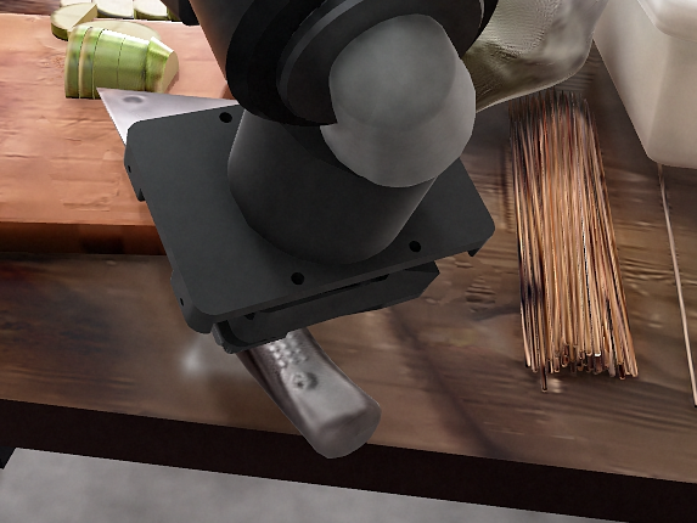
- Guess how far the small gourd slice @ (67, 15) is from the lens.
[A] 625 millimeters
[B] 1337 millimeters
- [A]
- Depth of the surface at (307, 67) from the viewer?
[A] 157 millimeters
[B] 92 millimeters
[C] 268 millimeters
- [A]
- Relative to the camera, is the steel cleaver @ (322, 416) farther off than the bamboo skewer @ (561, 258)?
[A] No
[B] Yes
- [A]
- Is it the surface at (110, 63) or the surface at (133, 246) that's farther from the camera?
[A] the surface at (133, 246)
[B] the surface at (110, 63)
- [B]
